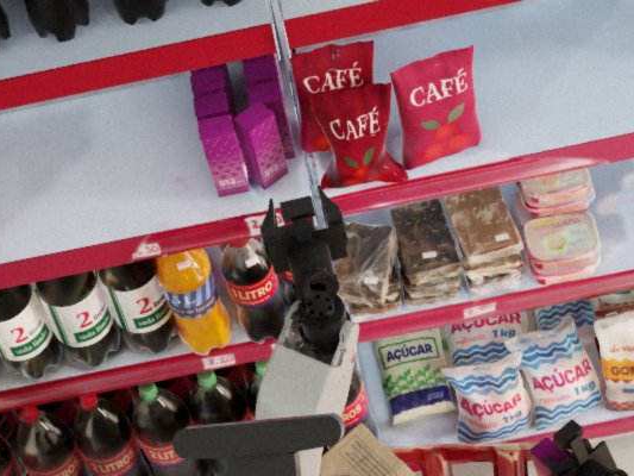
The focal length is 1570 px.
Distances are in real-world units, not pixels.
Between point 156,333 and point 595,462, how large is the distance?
0.723 m

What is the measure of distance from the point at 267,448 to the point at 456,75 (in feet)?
2.563

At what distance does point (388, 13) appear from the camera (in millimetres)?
1990

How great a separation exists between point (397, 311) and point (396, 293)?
0.062 metres

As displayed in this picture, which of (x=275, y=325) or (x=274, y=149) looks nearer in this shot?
(x=274, y=149)

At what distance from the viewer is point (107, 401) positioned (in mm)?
2646

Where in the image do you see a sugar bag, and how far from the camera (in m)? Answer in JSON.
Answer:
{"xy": [484, 393], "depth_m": 2.737}

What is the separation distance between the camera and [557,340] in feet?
9.084

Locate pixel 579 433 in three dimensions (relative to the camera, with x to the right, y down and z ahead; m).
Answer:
(0.406, 0.302, 2.429)

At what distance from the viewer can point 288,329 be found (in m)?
2.031

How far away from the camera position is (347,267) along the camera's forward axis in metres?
2.490

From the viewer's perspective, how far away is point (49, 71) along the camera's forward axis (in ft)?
6.540

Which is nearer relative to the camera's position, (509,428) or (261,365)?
(261,365)

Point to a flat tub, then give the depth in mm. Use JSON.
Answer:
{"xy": [589, 267], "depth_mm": 2520}

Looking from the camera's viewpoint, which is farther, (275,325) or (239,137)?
(275,325)

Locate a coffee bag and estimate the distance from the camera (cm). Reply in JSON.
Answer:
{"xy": [431, 121], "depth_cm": 222.9}

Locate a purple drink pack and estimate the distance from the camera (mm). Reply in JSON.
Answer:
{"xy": [262, 167], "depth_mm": 2272}

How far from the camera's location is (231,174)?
89.61 inches

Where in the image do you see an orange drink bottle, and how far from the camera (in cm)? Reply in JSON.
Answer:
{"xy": [190, 293], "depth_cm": 240.6}

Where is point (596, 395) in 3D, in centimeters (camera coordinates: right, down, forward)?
(49.8, 28.1, 280.5)

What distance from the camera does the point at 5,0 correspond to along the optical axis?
6.823 feet

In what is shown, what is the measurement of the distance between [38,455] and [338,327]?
83.3 centimetres
